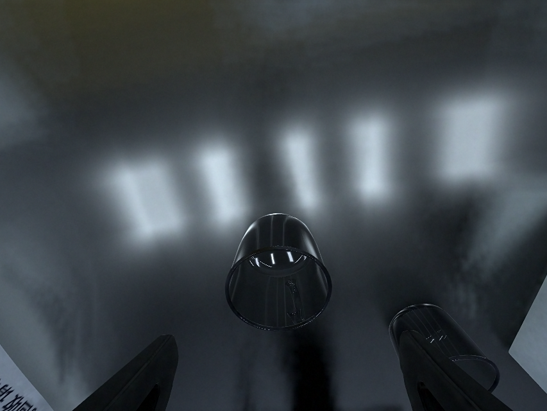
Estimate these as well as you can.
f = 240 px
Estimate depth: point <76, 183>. About 15.3 cm
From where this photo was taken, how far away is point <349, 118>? About 13.6 cm
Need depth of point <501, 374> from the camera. About 22.1 cm
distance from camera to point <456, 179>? About 14.9 cm
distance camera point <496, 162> About 14.4 cm
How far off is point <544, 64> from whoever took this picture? About 12.3 cm
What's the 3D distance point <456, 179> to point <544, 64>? About 7.1 cm
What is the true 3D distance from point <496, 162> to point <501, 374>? About 21.7 cm
